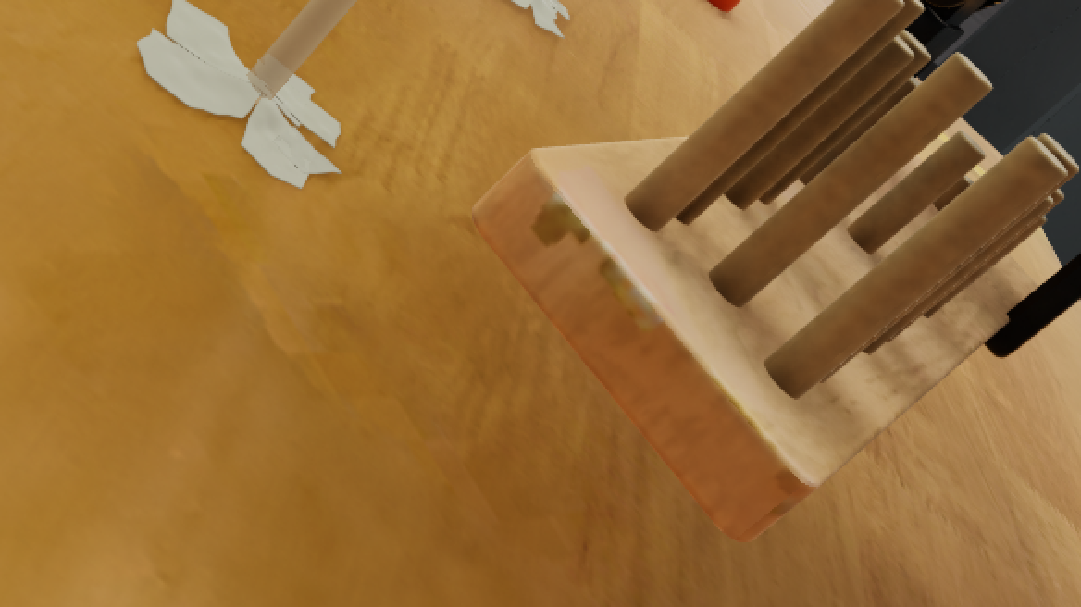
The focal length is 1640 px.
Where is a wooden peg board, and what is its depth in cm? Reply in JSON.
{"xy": [793, 297], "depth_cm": 23.2}
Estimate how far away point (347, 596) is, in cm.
23.2
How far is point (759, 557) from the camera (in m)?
0.338
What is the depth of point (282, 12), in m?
0.377
